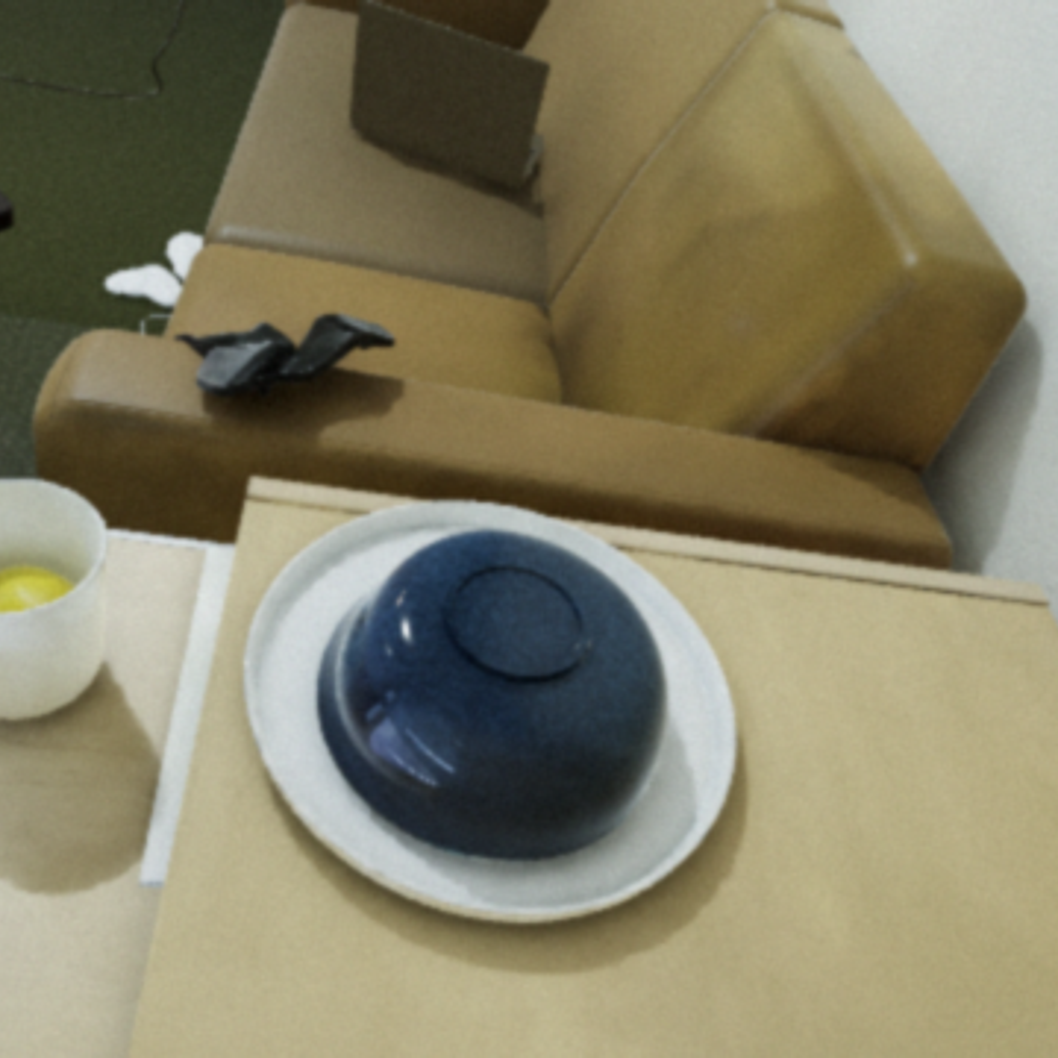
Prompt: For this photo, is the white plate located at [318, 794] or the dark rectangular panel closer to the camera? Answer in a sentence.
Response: Of the white plate located at [318, 794] and the dark rectangular panel, the one in front from the camera's view is the white plate.

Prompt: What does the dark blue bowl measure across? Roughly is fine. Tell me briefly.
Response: Edge to edge, the dark blue bowl spans 16cm.

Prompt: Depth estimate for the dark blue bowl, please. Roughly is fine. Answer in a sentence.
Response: Along the camera's viewing axis, the dark blue bowl is 48cm out.

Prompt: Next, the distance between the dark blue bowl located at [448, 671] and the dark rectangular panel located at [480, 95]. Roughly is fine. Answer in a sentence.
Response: Going straight from the dark blue bowl located at [448, 671] to the dark rectangular panel located at [480, 95] covers 123cm.

